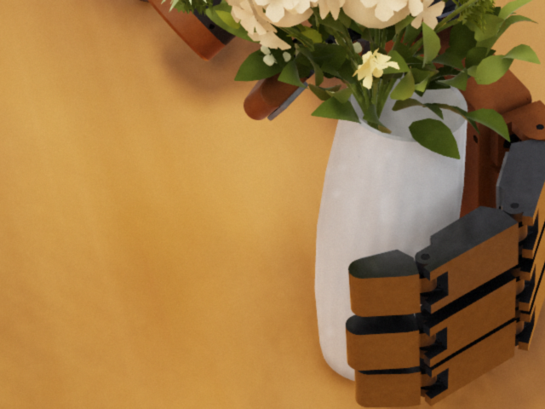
Find the depth of the surface at column 497, row 262. Use a full sentence.
The surface at column 497, row 262 sits 1.28 m from the camera.
How far back from the lens is the flower bouquet near column 486, row 23? Use a full sentence.
The depth of the flower bouquet near column 486, row 23 is 1.22 m.
Quick one: the surface at column 148, row 26 or the surface at column 369, row 101, which is farther out from the camera? Use a full sentence.
When the surface at column 369, row 101 and the surface at column 148, row 26 are compared by camera distance, the farther is the surface at column 148, row 26.
What's the depth to the surface at column 199, row 383? Use a full sentence.
From the lens, the surface at column 199, row 383 is about 1.38 m away.
